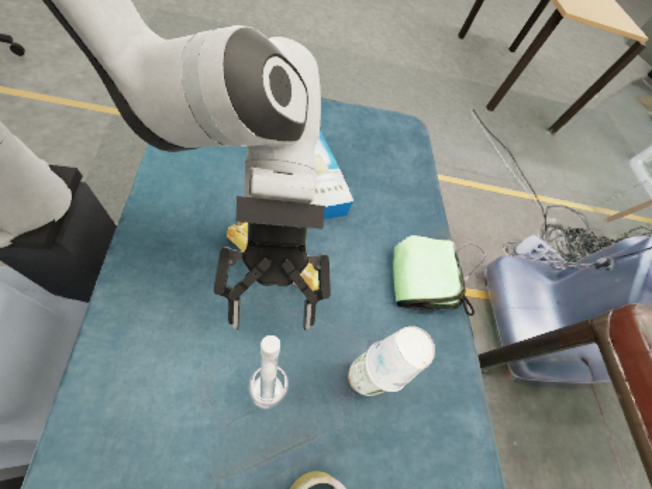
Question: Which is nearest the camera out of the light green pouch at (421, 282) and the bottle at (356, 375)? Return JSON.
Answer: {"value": "bottle"}

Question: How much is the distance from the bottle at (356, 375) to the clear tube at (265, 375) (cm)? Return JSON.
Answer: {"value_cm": 15.9}

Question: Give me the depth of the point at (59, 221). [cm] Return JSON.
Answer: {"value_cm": 56.9}

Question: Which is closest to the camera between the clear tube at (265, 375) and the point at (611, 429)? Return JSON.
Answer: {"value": "clear tube at (265, 375)"}

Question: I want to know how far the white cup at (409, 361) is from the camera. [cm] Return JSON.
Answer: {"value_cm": 34.9}

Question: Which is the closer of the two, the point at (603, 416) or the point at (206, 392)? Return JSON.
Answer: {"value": "point at (206, 392)"}

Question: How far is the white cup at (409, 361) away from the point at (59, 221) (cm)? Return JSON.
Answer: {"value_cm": 64.2}

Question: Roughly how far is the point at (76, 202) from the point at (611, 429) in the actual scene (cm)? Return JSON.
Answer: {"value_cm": 225.7}

